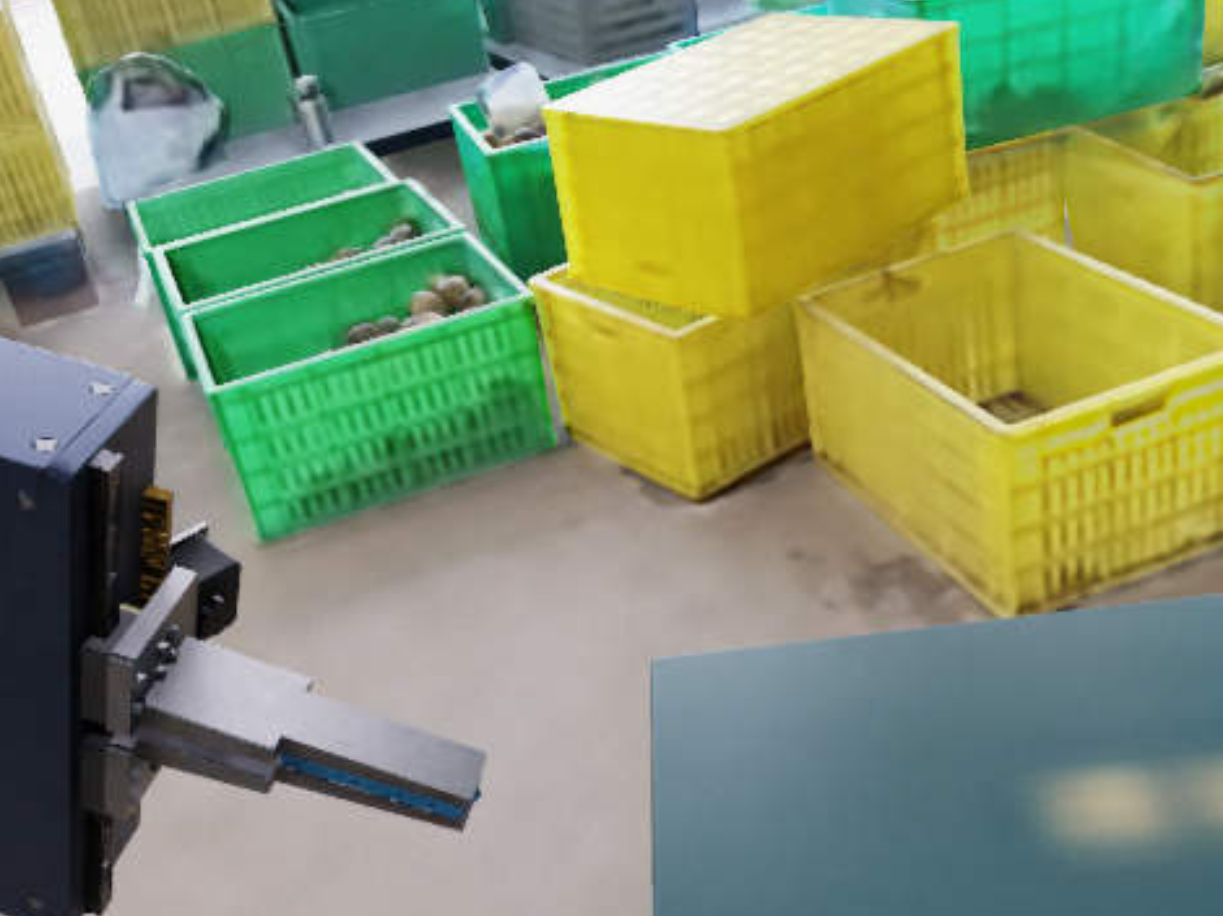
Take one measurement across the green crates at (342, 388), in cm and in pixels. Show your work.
Actual size ≈ 47.2 cm
Endpoints: (221, 429), (535, 324)
Apparent size = √((535 - 221)² + (429 - 324)²) = 331 px
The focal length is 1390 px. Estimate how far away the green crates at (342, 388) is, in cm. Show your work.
Distance from the camera = focal length × actual size / apparent size = 1390 × 47.2 / 331 = 198.2 cm
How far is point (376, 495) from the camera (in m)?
2.07
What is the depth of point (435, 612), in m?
1.80
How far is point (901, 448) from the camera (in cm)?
168.9
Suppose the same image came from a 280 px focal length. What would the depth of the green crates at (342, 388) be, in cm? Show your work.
Distance from the camera = focal length × actual size / apparent size = 280 × 47.2 / 331 = 39.9 cm
